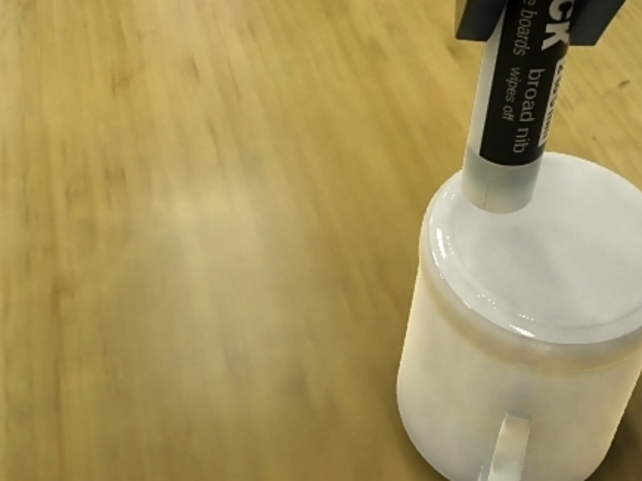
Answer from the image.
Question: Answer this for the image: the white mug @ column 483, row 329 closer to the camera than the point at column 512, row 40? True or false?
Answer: false

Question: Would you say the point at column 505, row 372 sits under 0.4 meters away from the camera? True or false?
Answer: true

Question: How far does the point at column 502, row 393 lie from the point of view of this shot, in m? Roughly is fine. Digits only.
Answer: 0.20

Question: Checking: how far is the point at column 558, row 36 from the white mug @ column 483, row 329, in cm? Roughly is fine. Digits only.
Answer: 7

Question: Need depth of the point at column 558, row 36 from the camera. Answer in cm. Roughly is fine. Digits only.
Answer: 15

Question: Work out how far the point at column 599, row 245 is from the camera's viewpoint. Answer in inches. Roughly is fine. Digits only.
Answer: 8

